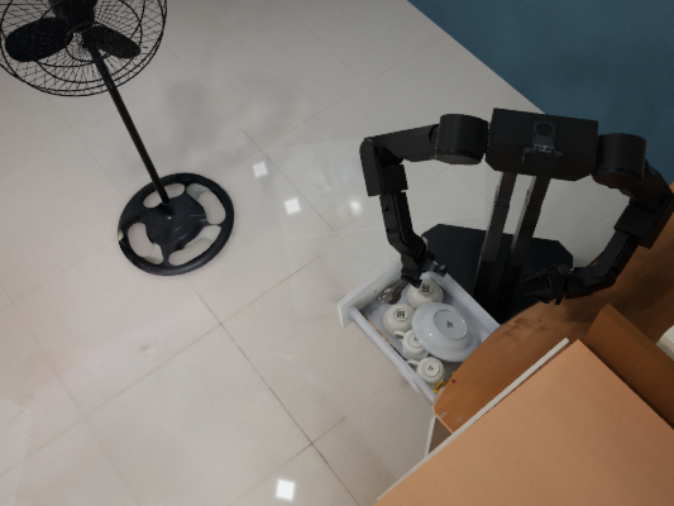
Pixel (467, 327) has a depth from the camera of 2.4 m.
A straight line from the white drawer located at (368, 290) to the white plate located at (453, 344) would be 0.3 m long.
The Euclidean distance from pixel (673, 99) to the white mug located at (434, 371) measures 1.5 m.
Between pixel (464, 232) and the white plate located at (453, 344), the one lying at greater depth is pixel (464, 232).
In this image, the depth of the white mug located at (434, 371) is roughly 2.3 m.
